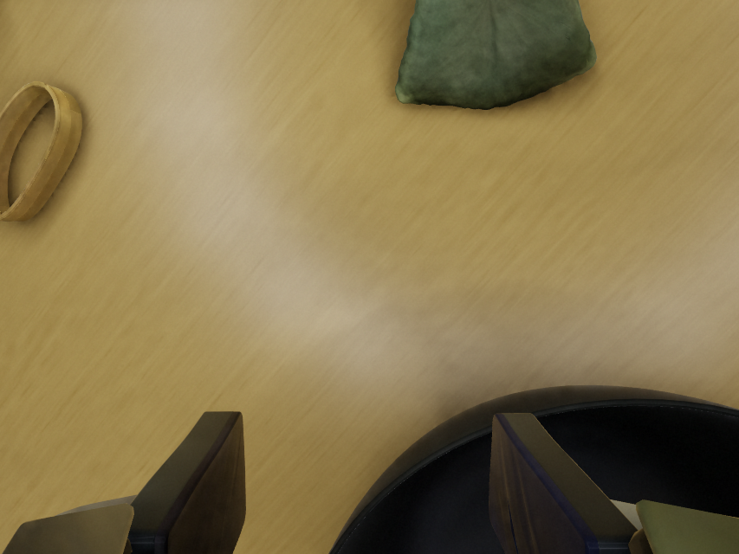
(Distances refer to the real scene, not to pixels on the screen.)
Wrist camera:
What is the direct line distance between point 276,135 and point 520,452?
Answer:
0.146 m or so.
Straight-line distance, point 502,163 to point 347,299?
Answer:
About 0.075 m apart.
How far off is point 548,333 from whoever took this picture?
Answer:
It's about 0.185 m away.
